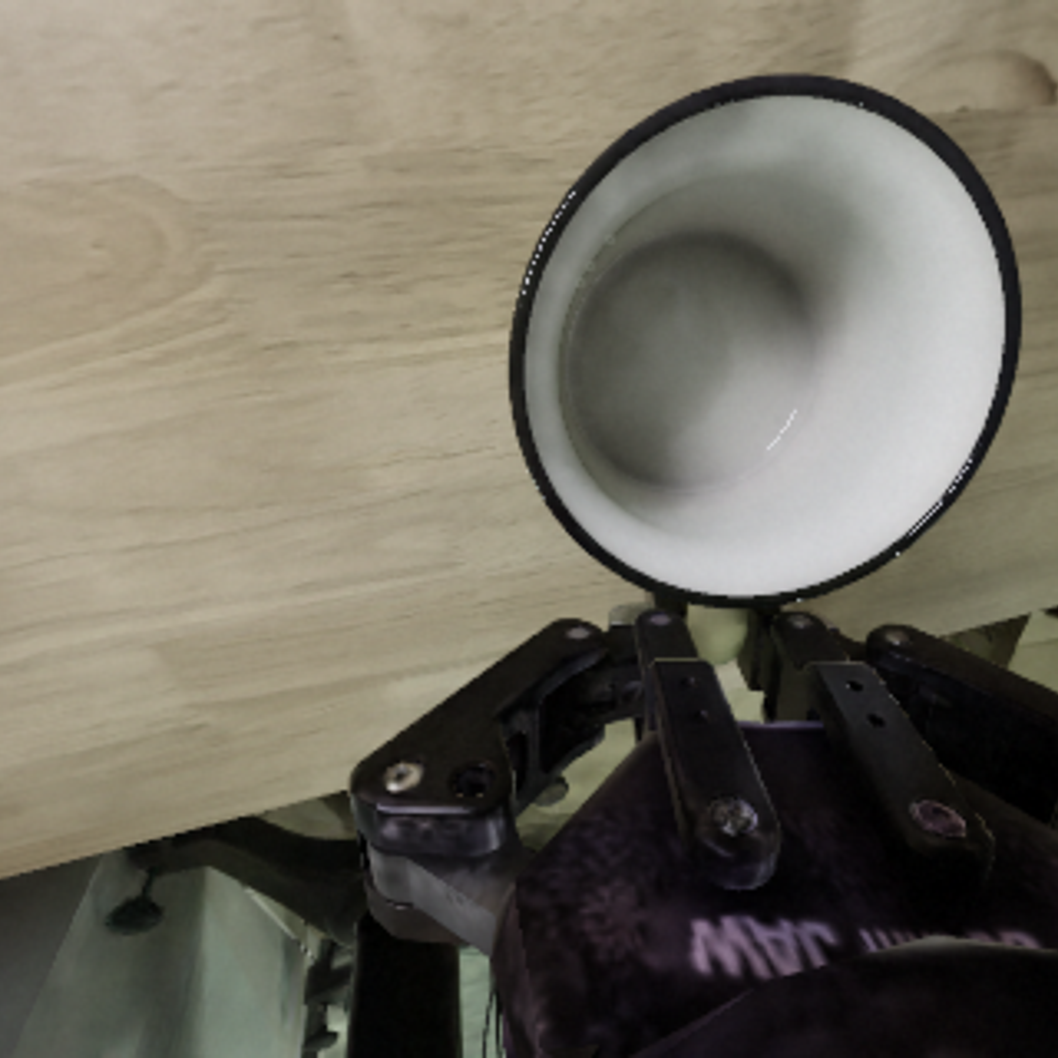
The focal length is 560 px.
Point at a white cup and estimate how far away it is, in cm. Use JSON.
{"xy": [679, 299], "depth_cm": 17.1}
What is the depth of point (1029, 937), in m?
0.061
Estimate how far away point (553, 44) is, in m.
0.150
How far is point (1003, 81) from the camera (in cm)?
18.3
